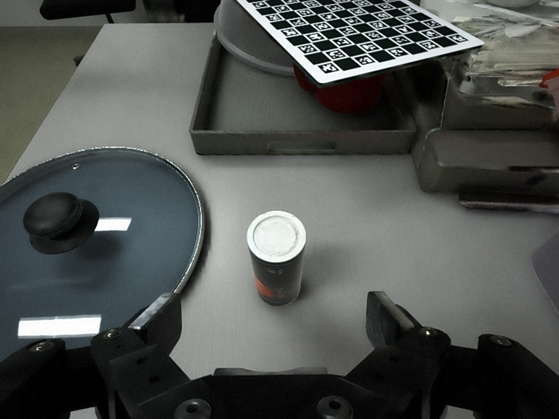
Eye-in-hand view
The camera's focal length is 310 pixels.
<question>quick check: the black handled utensil at (472, 200) left or right of the tool tip</question>
<answer>Right</answer>
<question>Is the gripper pointing at the spot at (309, 169) tightly enough, meaning within 4 cm? (yes/no)</question>
<answer>No</answer>
<question>The gripper needs to line up with the small black spice shaker at (289, 280); what side-to-side move does that take?</question>
<answer>Right by 1.0 cm</answer>
<question>how far the spot at (496, 103) from gripper fingers</question>
<answer>Around 31.0 cm</answer>
<question>In this image, how far are the gripper's fingertips from the spot at (493, 238)?</question>
<answer>Around 27.0 cm</answer>
